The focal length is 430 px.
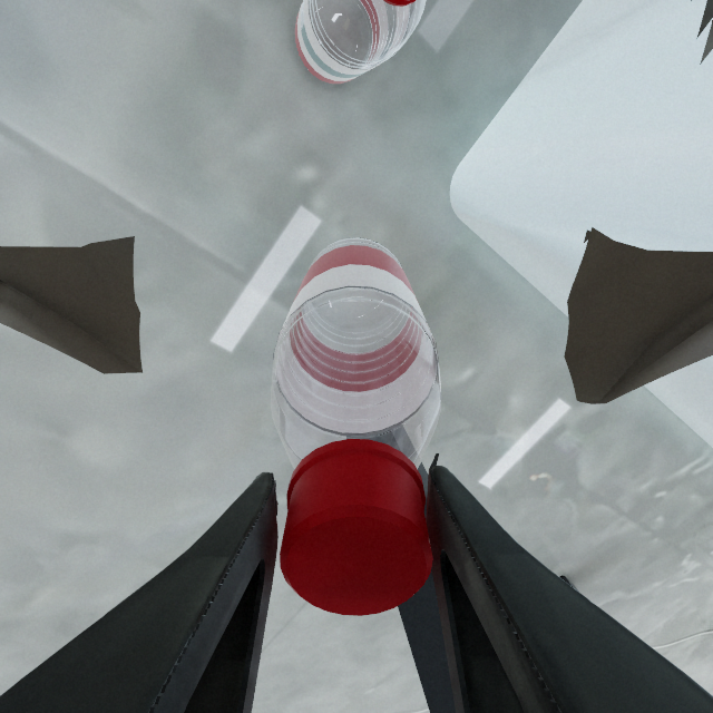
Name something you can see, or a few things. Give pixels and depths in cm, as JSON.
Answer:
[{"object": "empty bottle", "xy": [351, 331], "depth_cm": 12.9}]

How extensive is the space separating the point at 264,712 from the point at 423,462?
0.63m

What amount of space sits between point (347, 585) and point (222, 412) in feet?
1.48

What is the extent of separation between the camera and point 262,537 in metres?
0.09

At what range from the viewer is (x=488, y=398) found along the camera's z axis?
0.58m

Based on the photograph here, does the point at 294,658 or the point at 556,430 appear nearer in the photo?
the point at 556,430

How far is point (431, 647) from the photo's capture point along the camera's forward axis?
0.894 feet

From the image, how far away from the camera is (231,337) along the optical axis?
1.536ft

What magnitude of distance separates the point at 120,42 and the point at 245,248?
18.3 cm

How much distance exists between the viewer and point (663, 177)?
14.7 centimetres

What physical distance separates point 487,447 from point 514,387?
102 millimetres

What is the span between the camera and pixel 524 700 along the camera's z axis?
5.0cm

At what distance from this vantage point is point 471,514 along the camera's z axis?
7.9cm

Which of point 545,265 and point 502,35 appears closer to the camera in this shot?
point 545,265

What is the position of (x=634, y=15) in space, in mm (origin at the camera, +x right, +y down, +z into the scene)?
(160, -197, 248)

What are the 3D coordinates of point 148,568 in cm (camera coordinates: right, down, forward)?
(-28.8, 29.4, 59.5)

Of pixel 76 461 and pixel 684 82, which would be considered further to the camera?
pixel 76 461

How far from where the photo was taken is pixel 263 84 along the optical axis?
371 millimetres
